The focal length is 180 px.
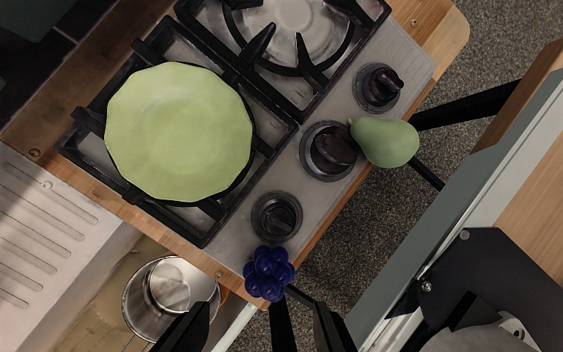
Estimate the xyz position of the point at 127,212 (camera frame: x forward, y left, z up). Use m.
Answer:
(0.165, 0.139, -0.033)

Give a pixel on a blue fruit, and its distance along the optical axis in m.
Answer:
[267,273], 0.143 m

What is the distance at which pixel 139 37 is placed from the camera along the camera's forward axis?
0.160 metres

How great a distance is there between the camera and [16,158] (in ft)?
0.495

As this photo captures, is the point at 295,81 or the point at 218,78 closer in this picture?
the point at 218,78

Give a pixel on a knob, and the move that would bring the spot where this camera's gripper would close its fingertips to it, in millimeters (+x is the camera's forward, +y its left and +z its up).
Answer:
(276, 220), offset (42, -8, 48)

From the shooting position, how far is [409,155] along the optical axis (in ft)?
0.476

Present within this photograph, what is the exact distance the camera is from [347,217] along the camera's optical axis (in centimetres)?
76.8

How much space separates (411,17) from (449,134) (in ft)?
2.870

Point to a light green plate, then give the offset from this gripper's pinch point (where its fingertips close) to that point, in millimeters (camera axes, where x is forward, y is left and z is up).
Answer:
(179,142), offset (28, 64, 109)

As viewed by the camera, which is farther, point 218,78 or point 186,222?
point 186,222

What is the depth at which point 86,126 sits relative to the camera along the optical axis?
13.0 cm

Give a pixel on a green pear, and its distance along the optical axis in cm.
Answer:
[399, 144], 14.1 cm

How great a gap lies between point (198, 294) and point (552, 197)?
467mm

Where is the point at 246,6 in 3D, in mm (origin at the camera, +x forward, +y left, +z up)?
(145, 28, 135)

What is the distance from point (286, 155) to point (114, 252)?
220mm

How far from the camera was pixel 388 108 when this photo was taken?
0.181m

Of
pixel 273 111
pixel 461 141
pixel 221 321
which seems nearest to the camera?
pixel 273 111

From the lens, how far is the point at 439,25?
0.199 metres

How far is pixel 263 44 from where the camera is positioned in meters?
0.145

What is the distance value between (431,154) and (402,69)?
32.65 inches
